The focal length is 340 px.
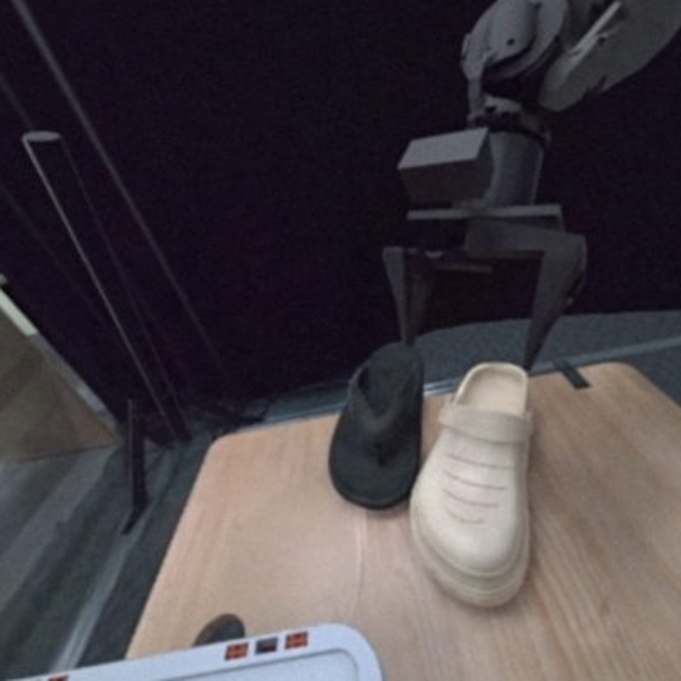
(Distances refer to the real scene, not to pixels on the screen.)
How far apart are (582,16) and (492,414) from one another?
317 mm

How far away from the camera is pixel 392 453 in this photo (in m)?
0.388

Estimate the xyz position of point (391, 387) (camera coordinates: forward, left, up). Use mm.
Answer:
(475, -85, -68)

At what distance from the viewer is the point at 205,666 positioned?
0.483 ft

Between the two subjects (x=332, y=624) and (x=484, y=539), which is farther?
(x=484, y=539)

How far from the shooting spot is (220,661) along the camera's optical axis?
14.7 centimetres

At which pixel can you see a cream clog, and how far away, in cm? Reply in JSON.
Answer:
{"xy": [468, 519], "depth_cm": 26.2}

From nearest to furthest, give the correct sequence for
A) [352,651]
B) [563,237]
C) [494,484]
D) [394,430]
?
[352,651]
[563,237]
[494,484]
[394,430]

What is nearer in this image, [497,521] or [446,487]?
[497,521]

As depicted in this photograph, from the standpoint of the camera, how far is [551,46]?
0.670 feet

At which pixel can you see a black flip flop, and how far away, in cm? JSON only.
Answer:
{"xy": [391, 409], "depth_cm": 38.7}

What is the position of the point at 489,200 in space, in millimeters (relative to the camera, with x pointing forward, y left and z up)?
(221, -107, 95)

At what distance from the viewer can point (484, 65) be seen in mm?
216

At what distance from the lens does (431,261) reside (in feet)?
0.940

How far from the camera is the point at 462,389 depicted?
0.392m

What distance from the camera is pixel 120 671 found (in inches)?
6.12

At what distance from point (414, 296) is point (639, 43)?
24.3 cm

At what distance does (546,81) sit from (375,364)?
0.386 m

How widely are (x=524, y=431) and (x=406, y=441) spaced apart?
142 millimetres
